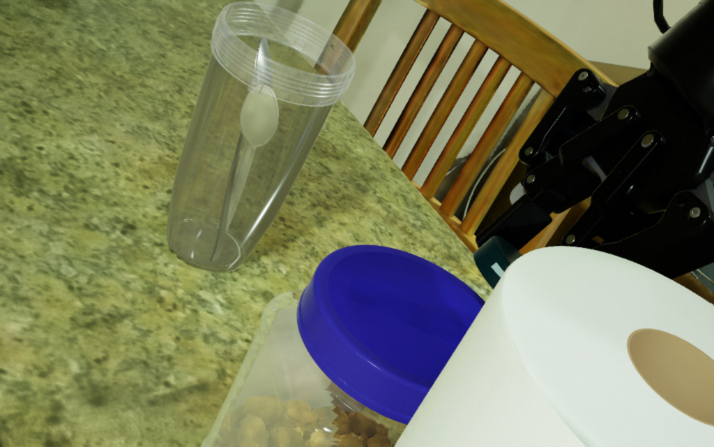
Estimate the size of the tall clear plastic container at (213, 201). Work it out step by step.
Actual size ≈ 20.1 cm
Edges: (226, 271), (293, 12)
Size in the image = √((293 − 226)² + (271 − 12)²) = 268 px
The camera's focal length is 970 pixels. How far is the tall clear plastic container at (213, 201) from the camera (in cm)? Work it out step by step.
Depth = focal length × actual size / size in the image = 970 × 20.1 / 268 = 72.8 cm
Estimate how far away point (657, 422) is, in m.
0.300
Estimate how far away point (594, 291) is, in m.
0.352
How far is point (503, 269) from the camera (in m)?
0.473
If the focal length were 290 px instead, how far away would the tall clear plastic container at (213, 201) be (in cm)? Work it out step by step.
Depth = focal length × actual size / size in the image = 290 × 20.1 / 268 = 21.8 cm
